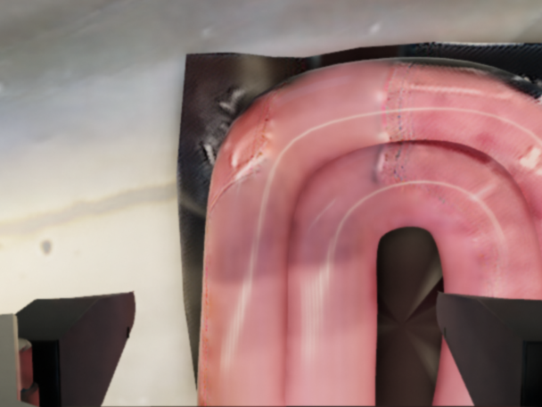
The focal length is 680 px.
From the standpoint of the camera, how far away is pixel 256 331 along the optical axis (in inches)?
6.94

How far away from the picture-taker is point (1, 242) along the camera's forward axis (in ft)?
0.646

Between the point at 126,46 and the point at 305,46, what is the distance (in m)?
0.048

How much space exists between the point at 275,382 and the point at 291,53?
0.291ft

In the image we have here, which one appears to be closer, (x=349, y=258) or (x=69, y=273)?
(x=349, y=258)

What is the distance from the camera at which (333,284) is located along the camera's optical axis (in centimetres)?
17.6

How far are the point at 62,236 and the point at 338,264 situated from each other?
8.2 cm

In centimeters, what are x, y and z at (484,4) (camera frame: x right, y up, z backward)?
(5.8, 5.4, -18.5)

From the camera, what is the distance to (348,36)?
0.604 ft

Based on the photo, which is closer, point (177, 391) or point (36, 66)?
point (36, 66)

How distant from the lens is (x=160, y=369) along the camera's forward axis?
0.663ft

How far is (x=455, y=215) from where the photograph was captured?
0.587 feet

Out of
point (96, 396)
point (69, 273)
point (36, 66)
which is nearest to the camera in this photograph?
point (96, 396)

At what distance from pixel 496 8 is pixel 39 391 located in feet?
0.499

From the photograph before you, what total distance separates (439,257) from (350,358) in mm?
41

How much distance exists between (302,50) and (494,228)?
0.070 metres

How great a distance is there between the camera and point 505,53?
190 millimetres

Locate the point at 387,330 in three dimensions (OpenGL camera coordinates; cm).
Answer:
(3.4, -3.7, -19.6)

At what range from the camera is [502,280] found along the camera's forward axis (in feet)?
0.589

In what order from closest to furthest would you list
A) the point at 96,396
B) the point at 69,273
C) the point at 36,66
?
the point at 96,396
the point at 36,66
the point at 69,273

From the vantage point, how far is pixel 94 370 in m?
0.124

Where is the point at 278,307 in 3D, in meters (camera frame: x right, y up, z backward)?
(0.002, -0.027, -0.179)

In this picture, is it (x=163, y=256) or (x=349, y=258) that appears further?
(x=163, y=256)
